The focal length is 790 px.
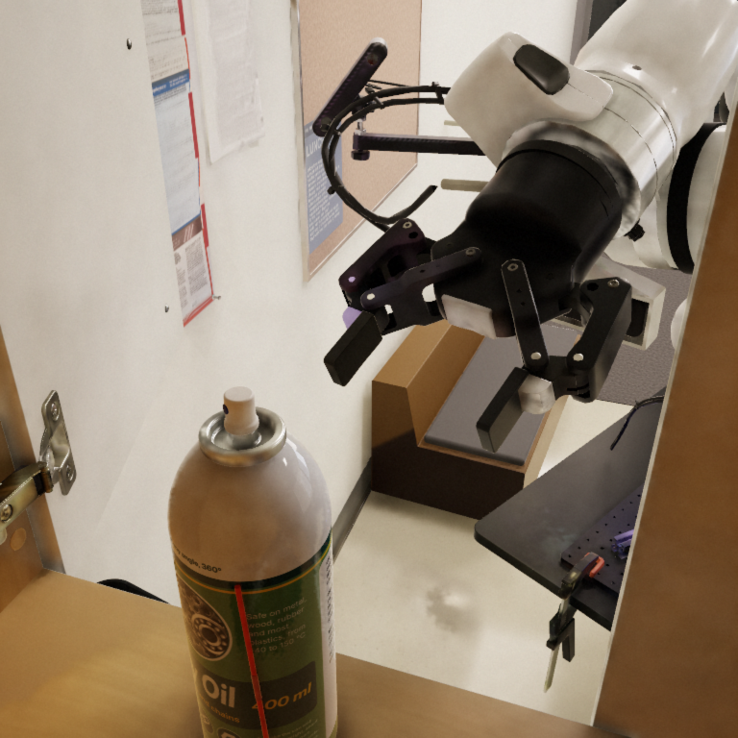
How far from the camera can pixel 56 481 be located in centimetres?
47.0

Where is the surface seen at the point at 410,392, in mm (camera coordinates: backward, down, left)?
(-2337, 69, -123)

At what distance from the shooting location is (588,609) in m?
1.15

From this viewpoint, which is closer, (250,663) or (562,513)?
(250,663)

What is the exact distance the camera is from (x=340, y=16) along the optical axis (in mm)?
1690

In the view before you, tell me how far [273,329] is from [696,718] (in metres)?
1.35

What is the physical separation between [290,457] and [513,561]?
1016 millimetres

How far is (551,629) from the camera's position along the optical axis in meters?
1.18

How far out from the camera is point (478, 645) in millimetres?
2100

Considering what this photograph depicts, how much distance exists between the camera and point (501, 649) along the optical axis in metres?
2.09

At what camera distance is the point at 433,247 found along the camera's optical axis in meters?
0.44

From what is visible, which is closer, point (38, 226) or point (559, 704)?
point (38, 226)

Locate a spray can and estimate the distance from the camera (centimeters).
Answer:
[254, 688], 32.1 centimeters

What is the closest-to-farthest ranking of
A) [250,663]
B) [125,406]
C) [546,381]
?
[250,663] → [546,381] → [125,406]

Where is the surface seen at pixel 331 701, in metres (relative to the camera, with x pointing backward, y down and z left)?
(-0.362, 0.151, 0.017)

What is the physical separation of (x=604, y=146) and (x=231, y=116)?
1017 mm

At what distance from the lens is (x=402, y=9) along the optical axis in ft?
6.85

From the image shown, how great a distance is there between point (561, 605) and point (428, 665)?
0.98m
